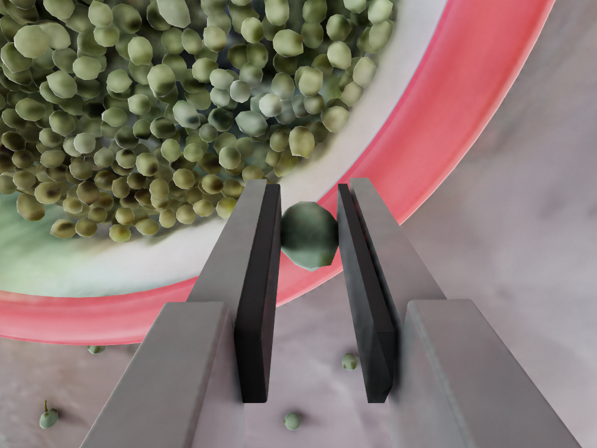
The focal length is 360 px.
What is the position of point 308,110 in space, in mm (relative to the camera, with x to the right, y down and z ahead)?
(5, -55, 171)

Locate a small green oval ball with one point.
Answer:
(51, 420)

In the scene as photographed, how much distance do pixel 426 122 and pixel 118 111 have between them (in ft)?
0.448

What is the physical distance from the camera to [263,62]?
0.165m

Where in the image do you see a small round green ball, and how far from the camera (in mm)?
(306, 230), 72 mm

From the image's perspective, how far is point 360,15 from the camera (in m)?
0.168

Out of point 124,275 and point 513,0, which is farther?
point 124,275

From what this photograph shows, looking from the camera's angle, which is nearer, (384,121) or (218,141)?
(384,121)

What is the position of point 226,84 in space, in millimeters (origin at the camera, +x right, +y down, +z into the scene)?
(-32, -62, 157)

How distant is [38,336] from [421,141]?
0.587ft

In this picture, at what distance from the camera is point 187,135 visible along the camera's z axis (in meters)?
0.185

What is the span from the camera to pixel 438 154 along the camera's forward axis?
0.408ft

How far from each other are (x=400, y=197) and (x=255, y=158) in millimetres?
91

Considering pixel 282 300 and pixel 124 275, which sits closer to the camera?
pixel 282 300

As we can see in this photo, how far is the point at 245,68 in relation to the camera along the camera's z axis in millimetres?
163

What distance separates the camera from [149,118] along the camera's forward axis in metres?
0.176

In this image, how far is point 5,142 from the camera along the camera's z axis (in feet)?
0.559

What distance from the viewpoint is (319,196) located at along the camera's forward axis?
0.476ft

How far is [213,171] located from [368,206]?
136 mm
